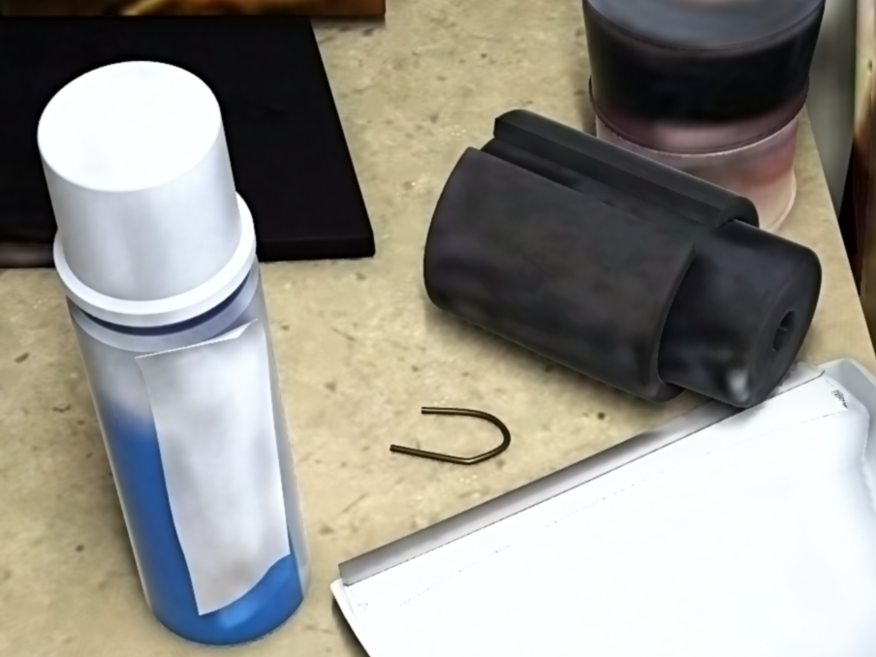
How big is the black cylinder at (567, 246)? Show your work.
True span ≈ 16.4 cm
Edges: (440, 196), (803, 341)
Apparent span = sqrt((803 - 440)^2 + (341 - 196)^2) = 391 px
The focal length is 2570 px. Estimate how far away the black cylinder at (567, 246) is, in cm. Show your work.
Depth = focal length * true span / apparent span = 2570 * 16.4 / 391 = 107.8 cm
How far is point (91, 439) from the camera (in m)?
1.101
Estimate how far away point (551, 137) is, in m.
1.081
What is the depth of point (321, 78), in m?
1.220
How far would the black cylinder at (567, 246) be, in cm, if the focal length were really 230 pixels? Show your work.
Depth = focal length * true span / apparent span = 230 * 16.4 / 391 = 9.6 cm
